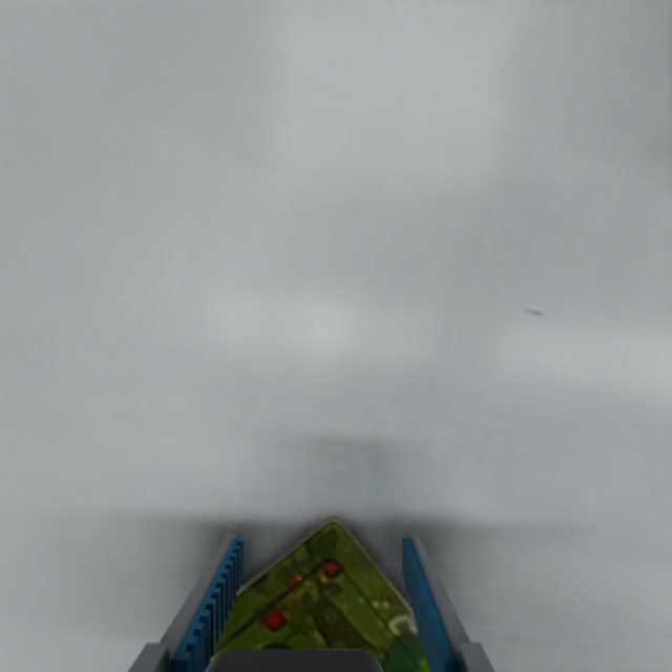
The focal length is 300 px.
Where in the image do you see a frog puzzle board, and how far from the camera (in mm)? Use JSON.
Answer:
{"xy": [397, 610], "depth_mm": 127}

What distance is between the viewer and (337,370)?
133 mm

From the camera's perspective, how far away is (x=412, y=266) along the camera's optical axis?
5.26 inches

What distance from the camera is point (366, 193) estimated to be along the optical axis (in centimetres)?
13.4

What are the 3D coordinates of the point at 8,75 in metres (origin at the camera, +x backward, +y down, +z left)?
(-0.135, -0.117, 0.147)

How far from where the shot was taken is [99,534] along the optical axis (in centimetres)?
13.3

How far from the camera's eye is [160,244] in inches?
5.28

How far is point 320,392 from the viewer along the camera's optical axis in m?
0.133

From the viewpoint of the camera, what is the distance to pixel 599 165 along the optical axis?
0.439 feet

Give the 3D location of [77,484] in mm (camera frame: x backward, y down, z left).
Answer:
(-133, 66, 115)

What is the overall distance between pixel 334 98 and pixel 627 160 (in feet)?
0.438

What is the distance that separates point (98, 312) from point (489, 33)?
215mm

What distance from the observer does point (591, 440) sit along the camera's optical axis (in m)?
0.133

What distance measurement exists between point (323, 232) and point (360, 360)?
59 mm

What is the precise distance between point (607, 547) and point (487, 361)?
0.097 metres
